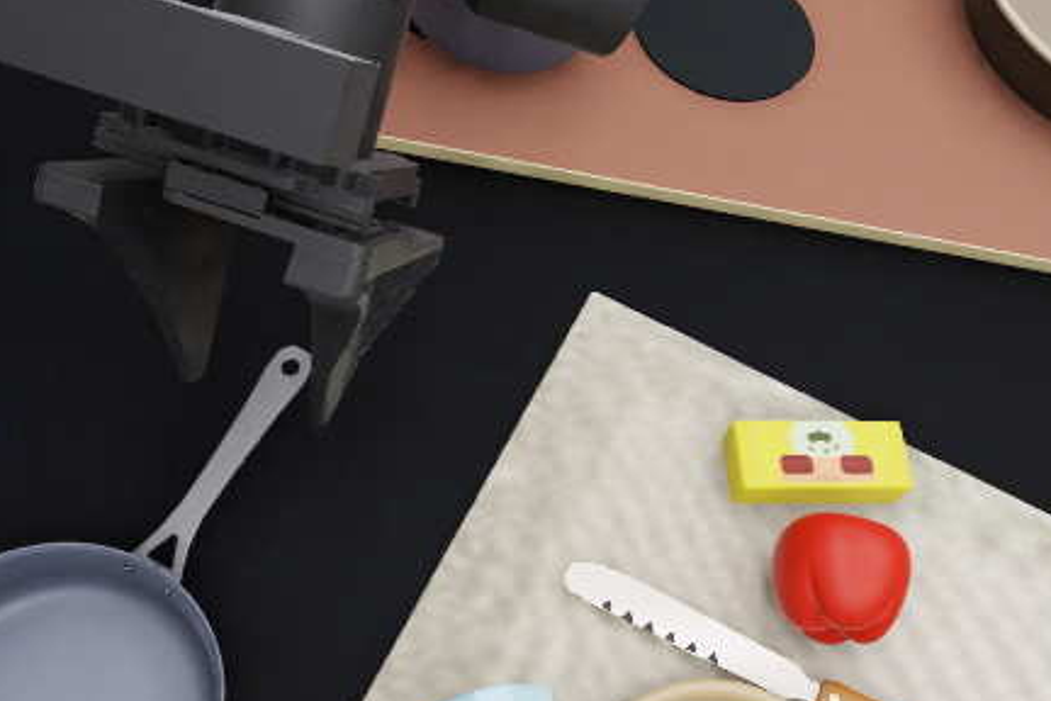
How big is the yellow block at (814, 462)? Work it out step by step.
True size: about 8.2 cm
Endpoints: (725, 462), (906, 462)
Size in pixels = 906 - 725 = 181 px
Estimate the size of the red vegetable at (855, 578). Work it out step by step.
True size: about 5.5 cm
Endpoints: (771, 578), (909, 578)
Size in pixels = 909 - 771 = 138 px
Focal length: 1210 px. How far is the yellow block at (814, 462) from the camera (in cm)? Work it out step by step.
Distance from the camera = focal length * true size / size in pixels = 1210 * 8.2 / 181 = 54.8 cm
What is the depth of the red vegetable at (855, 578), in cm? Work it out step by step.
Distance from the camera = focal length * true size / size in pixels = 1210 * 5.5 / 138 = 48.2 cm
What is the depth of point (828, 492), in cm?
53.1
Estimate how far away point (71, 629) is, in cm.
45.9
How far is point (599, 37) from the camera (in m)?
0.38
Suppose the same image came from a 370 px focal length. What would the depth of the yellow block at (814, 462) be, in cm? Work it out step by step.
Distance from the camera = focal length * true size / size in pixels = 370 * 8.2 / 181 = 16.8 cm
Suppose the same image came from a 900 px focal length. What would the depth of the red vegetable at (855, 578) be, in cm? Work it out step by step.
Distance from the camera = focal length * true size / size in pixels = 900 * 5.5 / 138 = 35.9 cm
